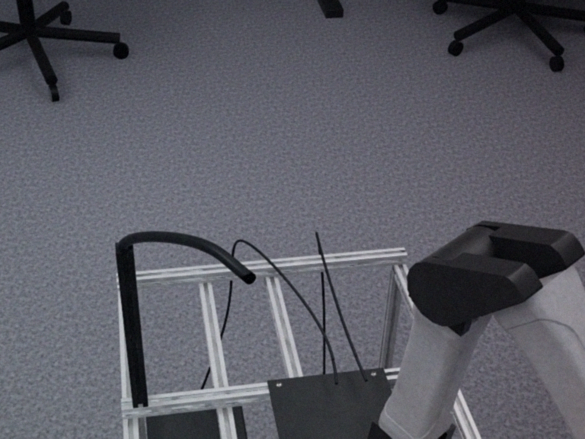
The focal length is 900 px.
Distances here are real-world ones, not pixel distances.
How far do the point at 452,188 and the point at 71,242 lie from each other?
1099 mm

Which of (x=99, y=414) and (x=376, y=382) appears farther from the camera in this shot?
(x=99, y=414)

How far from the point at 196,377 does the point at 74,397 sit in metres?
0.269

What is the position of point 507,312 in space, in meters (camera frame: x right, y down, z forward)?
(0.177, 0.076, 0.743)

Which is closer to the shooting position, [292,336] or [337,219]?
[292,336]

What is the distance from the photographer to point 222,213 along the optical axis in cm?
252.0

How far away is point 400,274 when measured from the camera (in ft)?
4.708

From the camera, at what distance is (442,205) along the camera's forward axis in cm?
258.1

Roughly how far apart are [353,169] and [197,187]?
47.4cm

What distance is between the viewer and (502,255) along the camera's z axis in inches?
31.08

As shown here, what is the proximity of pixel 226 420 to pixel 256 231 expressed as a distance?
1284mm

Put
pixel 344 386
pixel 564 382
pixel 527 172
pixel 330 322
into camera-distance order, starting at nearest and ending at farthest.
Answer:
pixel 564 382
pixel 344 386
pixel 330 322
pixel 527 172

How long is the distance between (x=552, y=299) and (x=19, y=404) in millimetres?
1496

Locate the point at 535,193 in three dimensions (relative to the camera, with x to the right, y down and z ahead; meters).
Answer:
(0.710, -0.077, 2.644)

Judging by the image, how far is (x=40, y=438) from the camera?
1.873 meters

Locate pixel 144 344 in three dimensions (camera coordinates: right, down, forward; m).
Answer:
(-0.346, 0.293, 2.100)

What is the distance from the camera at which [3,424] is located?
1.899 m

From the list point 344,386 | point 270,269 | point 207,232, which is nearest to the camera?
point 344,386

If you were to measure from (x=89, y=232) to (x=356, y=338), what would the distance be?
0.796m

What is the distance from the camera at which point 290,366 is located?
1.269 metres

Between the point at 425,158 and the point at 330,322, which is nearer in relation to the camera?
the point at 330,322

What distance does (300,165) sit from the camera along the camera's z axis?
2.722 meters

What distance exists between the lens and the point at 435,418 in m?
0.906
